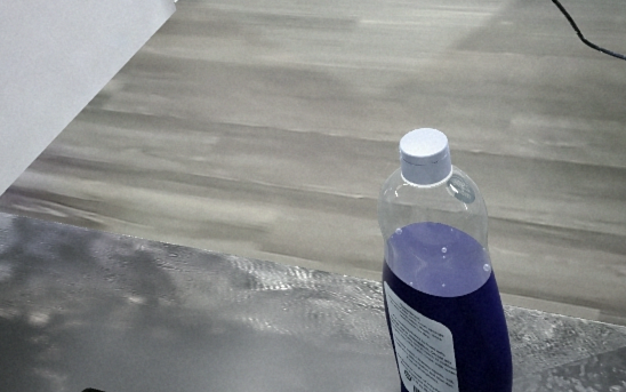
[request] how far apart the blue dish soap bottle at <456, 306> and the point at <193, 380>
[reply] The distance is about 0.294 meters.
[request] How much is the distance from the point at <303, 346> to the point at <62, 236>?
[reply] Straight line: 0.318 meters.
[request] Estimate how far from the lens the blue dish soap bottle at <456, 306> is.
[reply] Close to 0.577 meters.
[request] the depth at the point at <316, 390>?
[reply] The point at <316, 390> sits about 0.753 meters away.
[request] Please report the distance between the lens and the point at <62, 236>.
[reply] 0.960 meters from the camera.
[request] Tell me how far it is between the point at <209, 357> and the point at <0, 63>.
[reply] approx 0.589 meters
[request] Length of the straight line joining the point at <316, 390> and the point at <6, 220>?
[reply] Best guess: 0.437 meters.
[request] How far into the scene is the point at <0, 63>, counting from the camera?
[reply] Around 0.237 meters.
